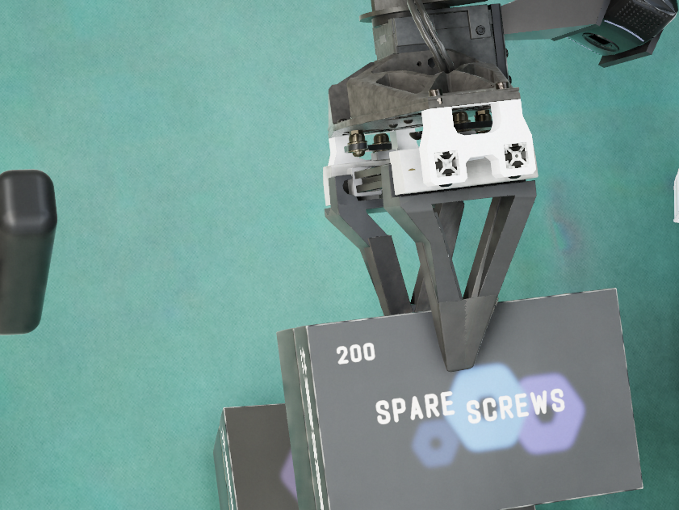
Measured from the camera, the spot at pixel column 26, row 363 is 107.2 centimeters away.
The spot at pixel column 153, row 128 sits 115.1 centimeters from the camera.
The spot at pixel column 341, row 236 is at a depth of 113.5 centimeters.
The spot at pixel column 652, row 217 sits 117.0 centimeters from the camera.
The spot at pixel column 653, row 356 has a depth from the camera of 112.7 centimeters.
